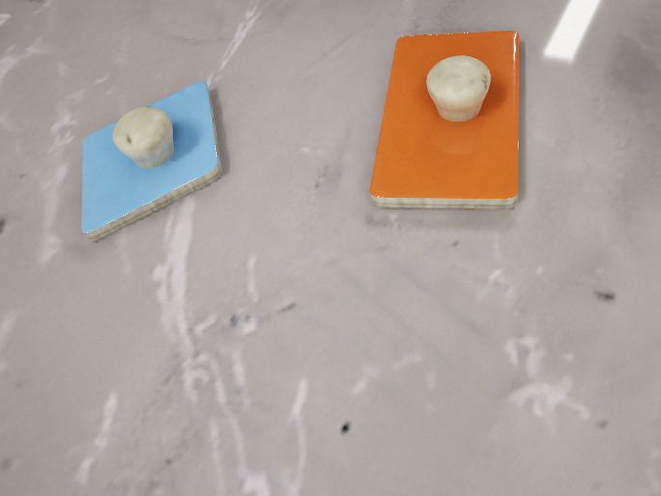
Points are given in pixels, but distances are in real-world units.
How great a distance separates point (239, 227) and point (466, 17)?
83mm

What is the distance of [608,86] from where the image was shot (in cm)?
14.9

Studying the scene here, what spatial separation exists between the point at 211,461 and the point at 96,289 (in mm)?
48

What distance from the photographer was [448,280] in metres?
0.126

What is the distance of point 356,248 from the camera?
134mm

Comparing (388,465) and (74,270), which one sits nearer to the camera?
(388,465)

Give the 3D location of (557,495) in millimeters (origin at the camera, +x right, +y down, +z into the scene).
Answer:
(34, 37, 99)

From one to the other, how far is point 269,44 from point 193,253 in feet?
0.229

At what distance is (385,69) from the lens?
6.56 inches

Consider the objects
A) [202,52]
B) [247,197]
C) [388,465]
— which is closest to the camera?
[388,465]

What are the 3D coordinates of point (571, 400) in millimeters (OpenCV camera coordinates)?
(39, 25, 108)

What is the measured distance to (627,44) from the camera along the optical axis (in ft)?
0.514

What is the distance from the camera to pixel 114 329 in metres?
0.133

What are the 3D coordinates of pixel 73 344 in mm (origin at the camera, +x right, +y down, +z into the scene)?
(-50, 19, 132)

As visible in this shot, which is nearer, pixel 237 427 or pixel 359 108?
pixel 237 427

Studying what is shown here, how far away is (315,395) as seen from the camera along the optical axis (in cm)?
11.6

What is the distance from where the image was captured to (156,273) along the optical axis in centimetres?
13.9

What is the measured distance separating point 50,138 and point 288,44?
66mm

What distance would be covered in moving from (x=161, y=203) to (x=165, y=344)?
3.6 centimetres

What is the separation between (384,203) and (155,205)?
5.1 centimetres

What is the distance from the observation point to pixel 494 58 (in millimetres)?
156

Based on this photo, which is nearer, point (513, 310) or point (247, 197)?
point (513, 310)

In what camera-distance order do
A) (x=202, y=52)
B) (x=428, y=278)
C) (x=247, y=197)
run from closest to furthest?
1. (x=428, y=278)
2. (x=247, y=197)
3. (x=202, y=52)
